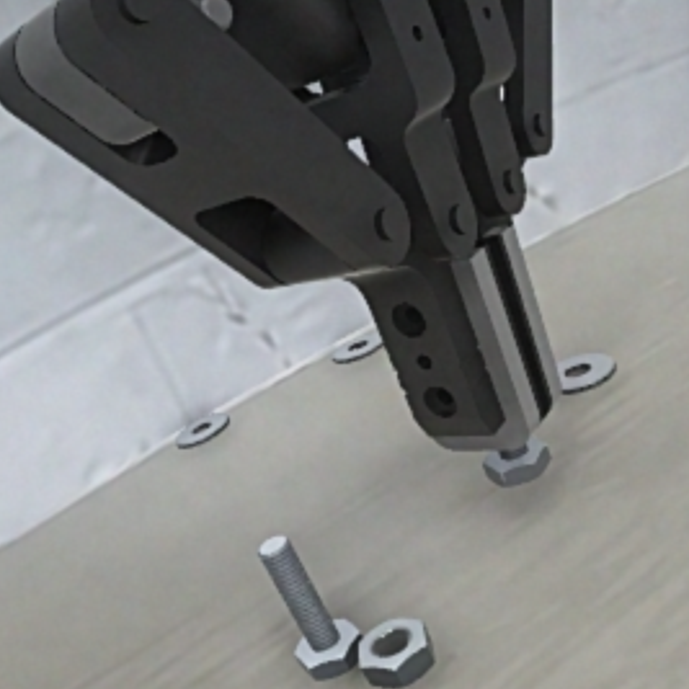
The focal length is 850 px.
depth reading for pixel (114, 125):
4 in.
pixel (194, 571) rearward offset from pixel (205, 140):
4 in.
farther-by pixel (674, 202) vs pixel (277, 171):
9 in.
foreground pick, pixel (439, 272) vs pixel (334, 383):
Pixel (439, 272).
